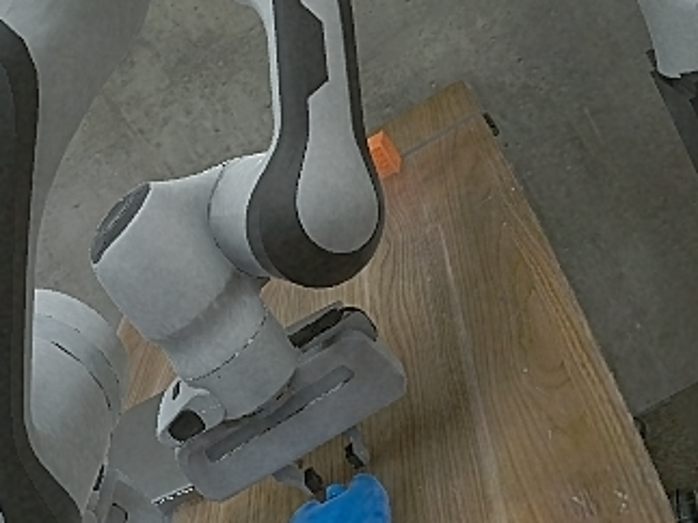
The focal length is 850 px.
<question>depth of the spot at pixel (502, 119)</question>
<answer>1.55m.</answer>
<question>What depth does the camera see the spot at pixel (346, 407) at?</question>
<answer>0.67m.</answer>
<question>Looking at this photo, is the spot at pixel (489, 495) or the spot at pixel (625, 368) farther from where the picture was taken?</question>
<answer>The spot at pixel (625, 368).</answer>
<question>is the spot at pixel (89, 273) further away than 2m from cam</question>
<answer>No.</answer>
<question>dist the spot at pixel (502, 119) to the spot at pixel (89, 273)?</question>
<answer>0.87m.</answer>
